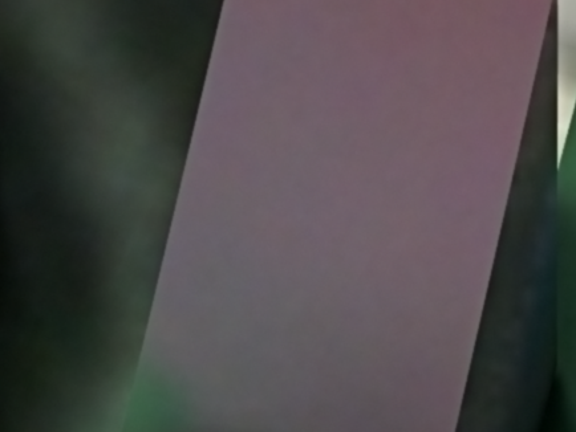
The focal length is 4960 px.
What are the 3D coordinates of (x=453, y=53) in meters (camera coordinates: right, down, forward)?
(0.015, -0.015, 0.445)

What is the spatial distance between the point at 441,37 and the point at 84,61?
6.74 inches

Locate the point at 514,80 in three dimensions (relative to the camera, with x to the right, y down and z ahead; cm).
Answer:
(2.0, -1.2, 44.3)

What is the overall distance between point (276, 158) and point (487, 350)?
26 mm

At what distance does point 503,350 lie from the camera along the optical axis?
46.4 centimetres

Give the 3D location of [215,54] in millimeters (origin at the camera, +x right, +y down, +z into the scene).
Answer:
(-7, -15, 452)

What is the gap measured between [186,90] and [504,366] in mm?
149

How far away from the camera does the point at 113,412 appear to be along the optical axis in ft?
1.943

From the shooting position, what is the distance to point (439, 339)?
43.9cm

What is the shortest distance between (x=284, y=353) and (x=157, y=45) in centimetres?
17.4

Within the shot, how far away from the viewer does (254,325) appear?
1.457 feet

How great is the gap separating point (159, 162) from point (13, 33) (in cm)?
2.6

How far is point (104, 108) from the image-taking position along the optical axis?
2.000ft

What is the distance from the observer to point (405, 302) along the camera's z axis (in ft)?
1.445

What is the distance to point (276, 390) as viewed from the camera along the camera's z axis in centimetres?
44.2

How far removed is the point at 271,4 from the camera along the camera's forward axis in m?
0.451

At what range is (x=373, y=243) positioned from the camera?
1.453 ft
